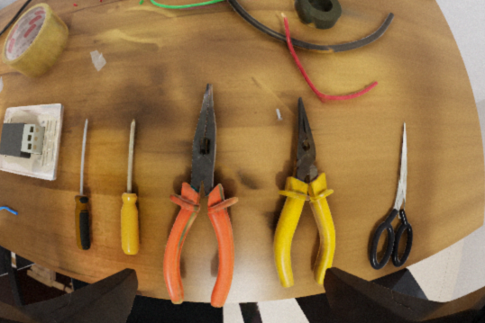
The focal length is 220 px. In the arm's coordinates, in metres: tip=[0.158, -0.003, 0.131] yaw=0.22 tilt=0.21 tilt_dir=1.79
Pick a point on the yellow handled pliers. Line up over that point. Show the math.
Yellow handled pliers: pixel (283, 230)
Where the gripper would land: (229, 238)
Offset right in the picture ≈ 0.044 m
Offset up in the picture ≈ 0.004 m
Picture right, in the arm's axes = (cos(yaw), sin(yaw)) = (cos(0.22), sin(0.22)) = (0.976, 0.218)
Picture up, in the arm's axes = (-sin(yaw), cos(yaw)) = (-0.218, 0.976)
Move = offset right × picture right + offset up × picture up = 0.044 × (0.976, 0.218) + 0.004 × (-0.218, 0.976) = (0.042, 0.013) m
New position = tip + move = (0.158, -0.003) + (0.042, 0.013) = (0.200, 0.010) m
Distance to move = √(0.042² + 0.013²) = 0.044 m
Lined up before the move (within 0.02 m)? 0.044 ≥ 0.02, so no
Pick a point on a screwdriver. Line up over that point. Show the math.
Screwdriver: pixel (127, 219)
Where the gripper would land: (229, 238)
Offset right in the picture ≈ -0.089 m
Offset up in the picture ≈ 0.009 m
Picture right, in the arm's axes = (cos(yaw), sin(yaw)) = (cos(0.22), sin(0.22)) = (0.976, 0.218)
Picture up, in the arm's axes = (-sin(yaw), cos(yaw)) = (-0.218, 0.976)
Move = offset right × picture right + offset up × picture up = -0.089 × (0.976, 0.218) + 0.009 × (-0.218, 0.976) = (-0.089, -0.011) m
New position = tip + move = (0.158, -0.003) + (-0.089, -0.011) = (0.069, -0.014) m
Distance to move = √((-0.089)² + (-0.011)²) = 0.090 m
Lined up before the move (within 0.02 m)? 0.090 ≥ 0.02, so no
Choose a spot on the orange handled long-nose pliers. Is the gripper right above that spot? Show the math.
Orange handled long-nose pliers: pixel (191, 206)
Where the gripper would land: (229, 238)
Offset right in the picture ≈ -0.030 m
Offset up in the picture ≈ 0.026 m
Picture right, in the arm's axes = (cos(yaw), sin(yaw)) = (cos(0.22), sin(0.22)) = (0.976, 0.218)
Picture up, in the arm's axes = (-sin(yaw), cos(yaw)) = (-0.218, 0.976)
Move = offset right × picture right + offset up × picture up = -0.030 × (0.976, 0.218) + 0.026 × (-0.218, 0.976) = (-0.035, 0.019) m
New position = tip + move = (0.158, -0.003) + (-0.035, 0.019) = (0.123, 0.016) m
Distance to move = √((-0.035)² + 0.019²) = 0.040 m
Lined up (within 0.02 m)? 0.040 ≥ 0.02, so no
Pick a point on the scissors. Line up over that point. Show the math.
Scissors: pixel (396, 210)
Where the gripper would land: (229, 238)
Offset right in the picture ≈ 0.177 m
Offset up in the picture ≈ 0.004 m
Picture right, in the arm's axes = (cos(yaw), sin(yaw)) = (cos(0.22), sin(0.22)) = (0.976, 0.218)
Picture up, in the arm's axes = (-sin(yaw), cos(yaw)) = (-0.218, 0.976)
Move = offset right × picture right + offset up × picture up = 0.177 × (0.976, 0.218) + 0.004 × (-0.218, 0.976) = (0.172, 0.042) m
New position = tip + move = (0.158, -0.003) + (0.172, 0.042) = (0.330, 0.039) m
Distance to move = √(0.172² + 0.042²) = 0.177 m
Lined up before the move (within 0.02 m)? 0.177 ≥ 0.02, so no
